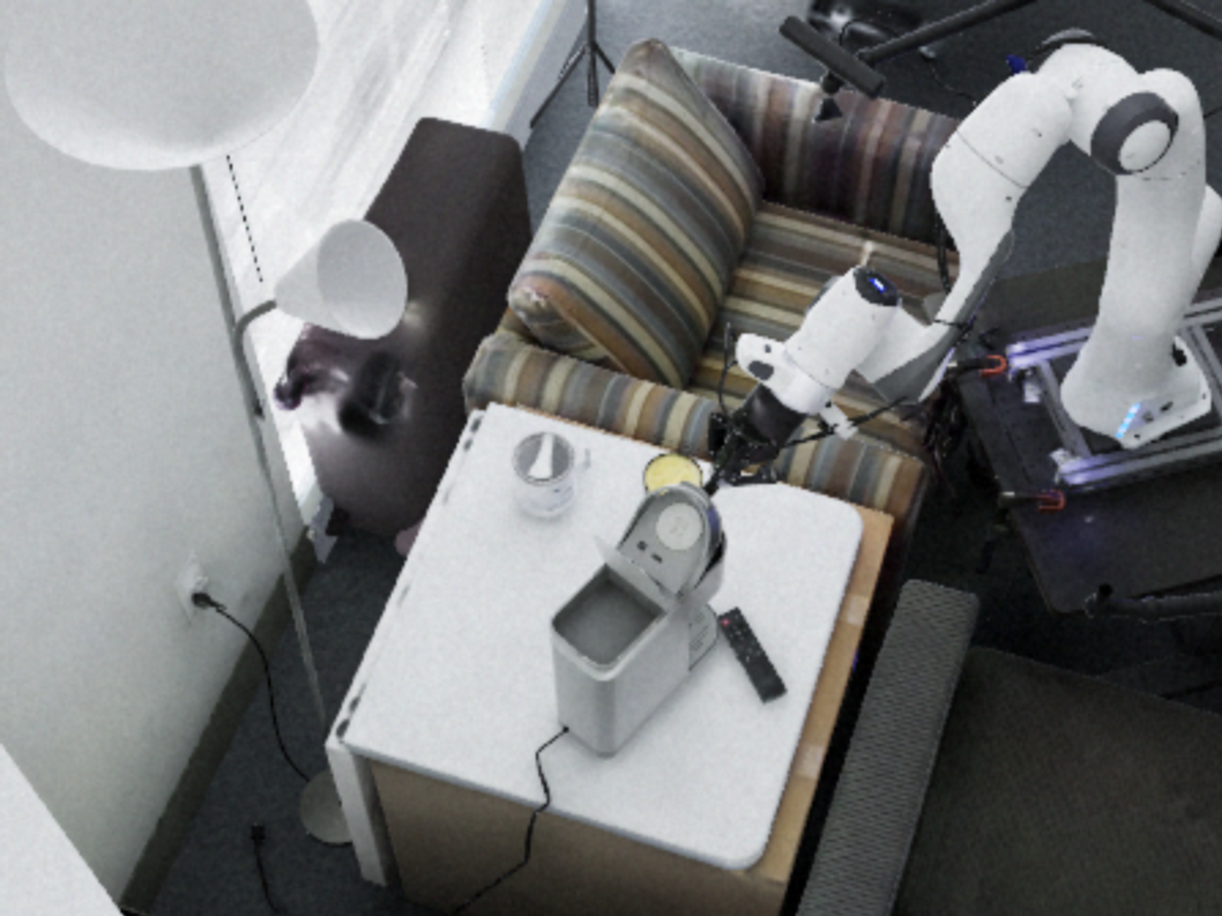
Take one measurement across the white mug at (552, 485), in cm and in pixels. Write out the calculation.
True size ≈ 11.5 cm
Opposite edges: (519, 502), (587, 468)
Size in pixels = √((587 − 519)² + (502 − 468)²) = 76 px
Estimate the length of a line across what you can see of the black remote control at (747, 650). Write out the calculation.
True size ≈ 15.3 cm
Opposite edges: (725, 612), (777, 699)
Size in pixels = √((777 − 725)² + (699 − 612)²) = 101 px
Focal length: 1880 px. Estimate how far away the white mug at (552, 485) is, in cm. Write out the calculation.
Depth = focal length × true size ÷ size in pixels = 1880 × 11.5 ÷ 76 = 284.5 cm
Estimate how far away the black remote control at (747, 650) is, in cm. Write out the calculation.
Depth = focal length × true size ÷ size in pixels = 1880 × 15.3 ÷ 101 = 284.8 cm
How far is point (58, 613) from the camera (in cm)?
253.6
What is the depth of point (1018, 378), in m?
2.882
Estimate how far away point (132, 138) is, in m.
1.754
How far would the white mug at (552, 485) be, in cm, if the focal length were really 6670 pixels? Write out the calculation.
Depth = focal length × true size ÷ size in pixels = 6670 × 11.5 ÷ 76 = 1009.3 cm
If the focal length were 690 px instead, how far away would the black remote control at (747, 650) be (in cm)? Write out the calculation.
Depth = focal length × true size ÷ size in pixels = 690 × 15.3 ÷ 101 = 104.5 cm
